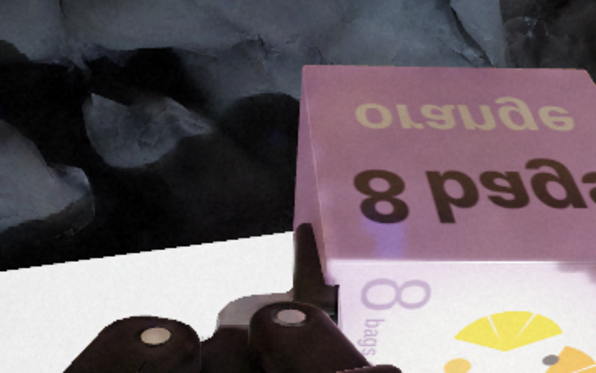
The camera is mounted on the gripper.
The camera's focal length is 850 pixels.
distance between the surface at 461,338 and the surface at 570,315	1.9 centimetres.
estimated 3D distance, the surface at 22,198 to the surface at 198,110	7.2 centimetres.
the surface at 89,12 vs the surface at 570,315 nearer	The surface at 570,315.
distance from camera to the surface at 198,110	32.3 centimetres.
